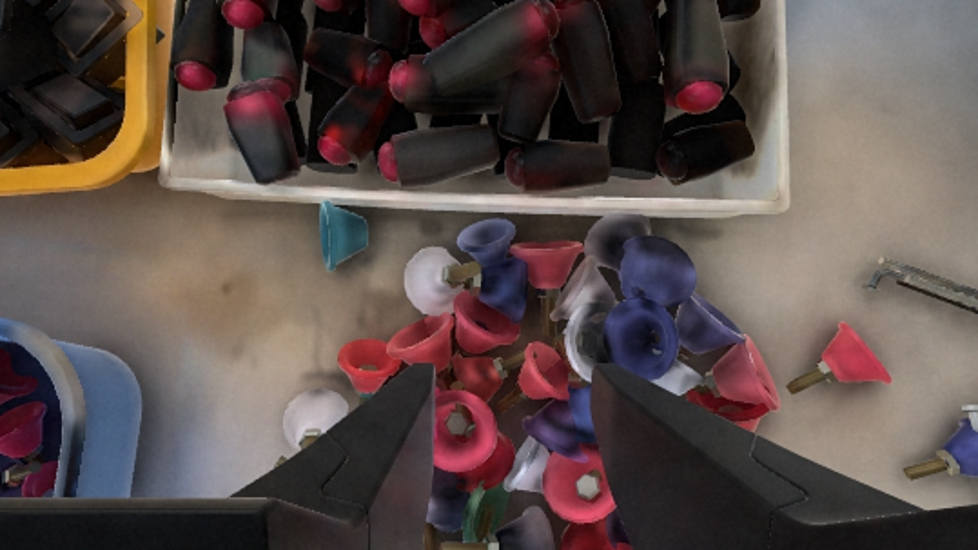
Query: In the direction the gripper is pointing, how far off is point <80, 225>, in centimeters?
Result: 11.8 cm
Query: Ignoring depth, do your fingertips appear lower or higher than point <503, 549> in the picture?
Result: higher
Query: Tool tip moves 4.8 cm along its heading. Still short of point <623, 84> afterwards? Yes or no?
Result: yes
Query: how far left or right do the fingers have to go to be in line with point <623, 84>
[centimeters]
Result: 4.5 cm right
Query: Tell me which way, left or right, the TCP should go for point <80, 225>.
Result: left
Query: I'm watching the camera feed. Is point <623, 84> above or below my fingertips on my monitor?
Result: above
